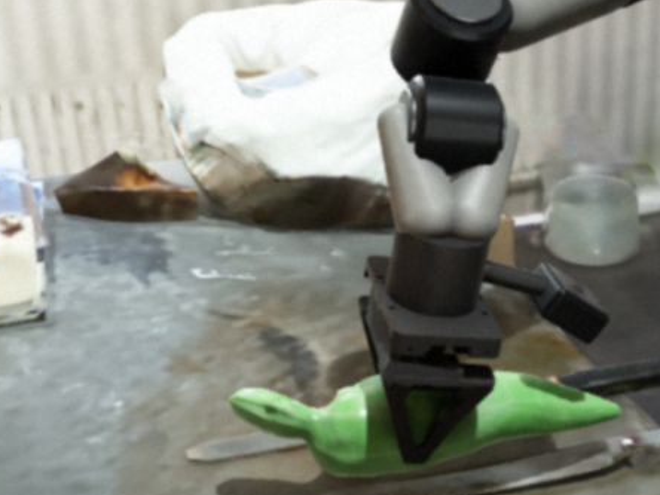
the green icing bag seen at (518, 412) distance from lens (centimetres) ... 67.0
farther from lens, the dark brown wedge seen at (152, 193) or the palette knife seen at (647, 370) ... dark brown wedge
range the palette knife seen at (647, 370) to the dark brown wedge seen at (152, 193) (centimetres) ... 57.5
depth order the surface at (256, 118) vs the surface at (430, 237) - farther ... surface at (256, 118)
the green icing bag seen at (518, 412) distance from the surface at (366, 201) (centimetres) ... 44.8
est. distance the surface at (23, 220) to the surface at (256, 118) (centimetres) ... 24.2
viewer distance to the surface at (366, 201) (centimetres) ... 108.5
